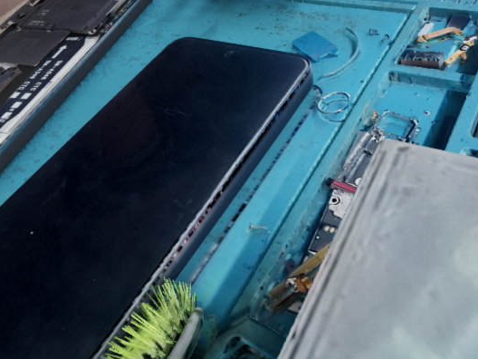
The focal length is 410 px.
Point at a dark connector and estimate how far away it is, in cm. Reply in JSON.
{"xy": [436, 58], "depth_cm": 15.2}
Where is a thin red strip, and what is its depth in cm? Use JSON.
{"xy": [344, 187], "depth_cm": 12.6}
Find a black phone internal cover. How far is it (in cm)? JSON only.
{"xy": [26, 42], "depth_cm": 21.9}
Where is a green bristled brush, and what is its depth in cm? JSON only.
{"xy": [169, 313], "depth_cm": 10.4}
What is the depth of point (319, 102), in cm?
15.5
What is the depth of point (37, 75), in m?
0.20
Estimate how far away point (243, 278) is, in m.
0.12
